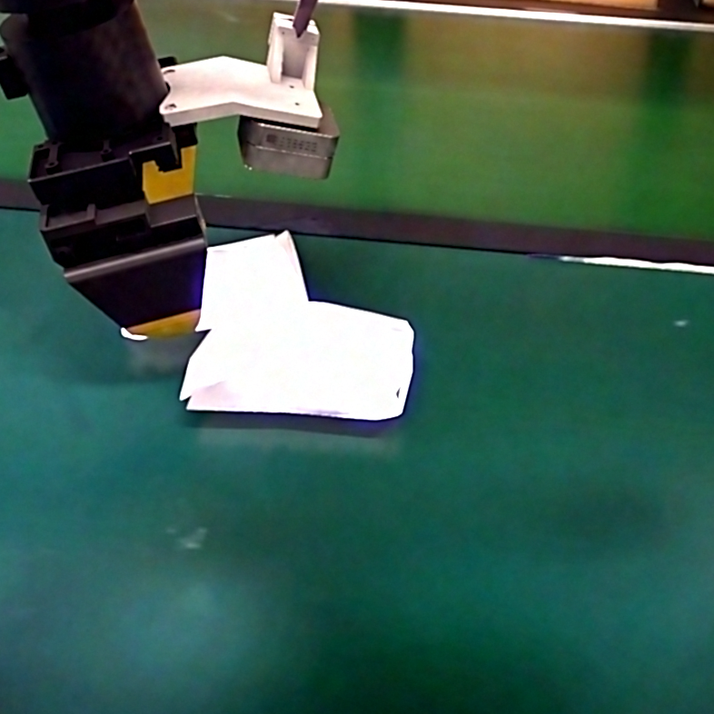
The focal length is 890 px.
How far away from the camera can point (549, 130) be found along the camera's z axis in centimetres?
65.9

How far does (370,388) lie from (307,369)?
0.100ft

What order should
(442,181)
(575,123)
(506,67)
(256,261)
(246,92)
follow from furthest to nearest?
(506,67) → (575,123) → (442,181) → (256,261) → (246,92)

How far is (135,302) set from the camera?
1.312ft

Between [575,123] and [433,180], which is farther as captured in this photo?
[575,123]

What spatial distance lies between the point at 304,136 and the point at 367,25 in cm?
48.6

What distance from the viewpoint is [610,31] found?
2.744 feet

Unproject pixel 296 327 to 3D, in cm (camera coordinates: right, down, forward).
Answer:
(-2.8, -1.4, 42.9)

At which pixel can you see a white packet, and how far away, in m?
(332,377), 0.402 m

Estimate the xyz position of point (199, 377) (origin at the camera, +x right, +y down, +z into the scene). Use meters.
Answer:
(-0.069, 0.009, 0.402)

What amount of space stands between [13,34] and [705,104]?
53.7cm

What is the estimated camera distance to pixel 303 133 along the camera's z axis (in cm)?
40.5

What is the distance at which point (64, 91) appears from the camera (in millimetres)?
379

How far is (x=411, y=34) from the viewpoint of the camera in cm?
82.3

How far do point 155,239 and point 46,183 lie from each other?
47mm

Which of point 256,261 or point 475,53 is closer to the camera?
point 256,261

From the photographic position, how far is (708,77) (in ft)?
2.44

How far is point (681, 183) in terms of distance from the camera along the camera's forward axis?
0.59 meters
